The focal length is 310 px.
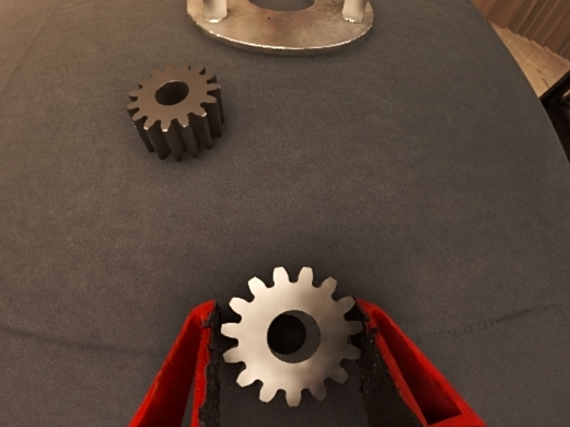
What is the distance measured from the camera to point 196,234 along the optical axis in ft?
0.405

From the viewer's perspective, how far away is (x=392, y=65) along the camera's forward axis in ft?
0.573

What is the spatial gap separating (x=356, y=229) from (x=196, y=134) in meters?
0.082

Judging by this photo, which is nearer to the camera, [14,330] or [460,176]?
[14,330]

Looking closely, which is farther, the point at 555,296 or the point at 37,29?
the point at 37,29

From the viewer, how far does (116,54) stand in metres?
0.162

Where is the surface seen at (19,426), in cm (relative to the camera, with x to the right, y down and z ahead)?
(-12.4, 10.2, 7.9)

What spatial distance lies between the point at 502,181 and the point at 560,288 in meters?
0.078

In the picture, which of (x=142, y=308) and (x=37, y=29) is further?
(x=37, y=29)

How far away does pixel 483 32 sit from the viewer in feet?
0.714

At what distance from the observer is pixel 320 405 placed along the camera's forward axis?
0.338 ft

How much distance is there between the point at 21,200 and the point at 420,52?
272 mm

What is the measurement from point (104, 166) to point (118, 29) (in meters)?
0.125

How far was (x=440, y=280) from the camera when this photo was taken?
0.126 m

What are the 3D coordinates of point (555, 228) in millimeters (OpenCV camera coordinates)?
(177, 8, 145)

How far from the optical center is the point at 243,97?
0.499 ft

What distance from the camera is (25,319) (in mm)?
99
